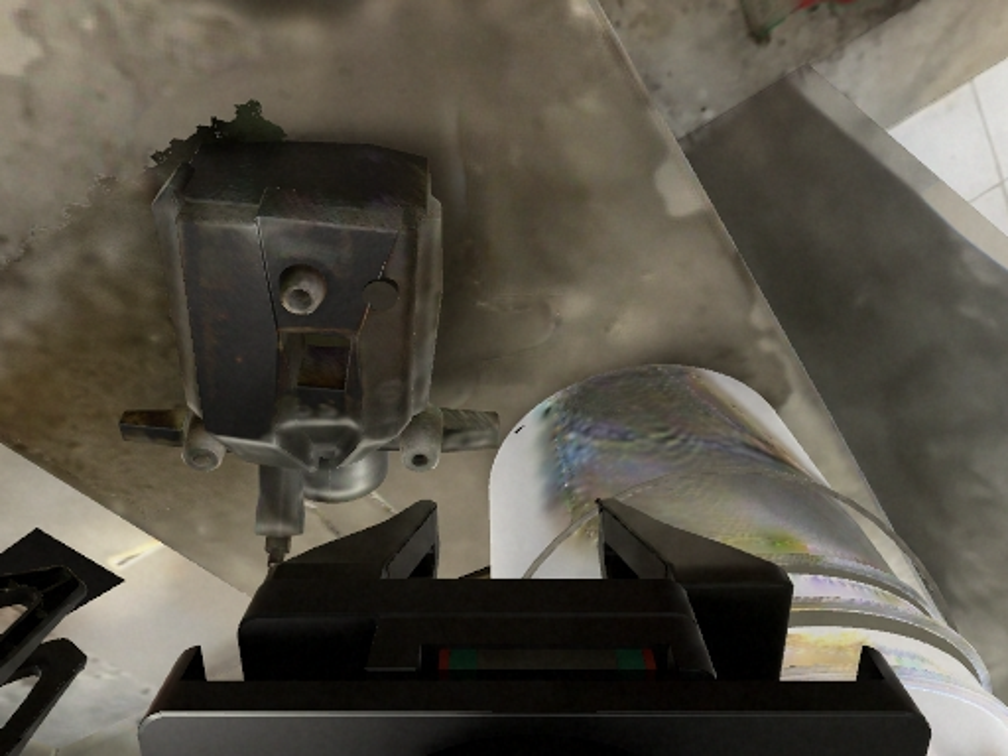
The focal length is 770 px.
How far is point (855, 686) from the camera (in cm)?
9.9
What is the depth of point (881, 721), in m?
0.096
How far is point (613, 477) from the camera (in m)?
0.307
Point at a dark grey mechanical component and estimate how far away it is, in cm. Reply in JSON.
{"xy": [312, 266], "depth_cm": 24.8}
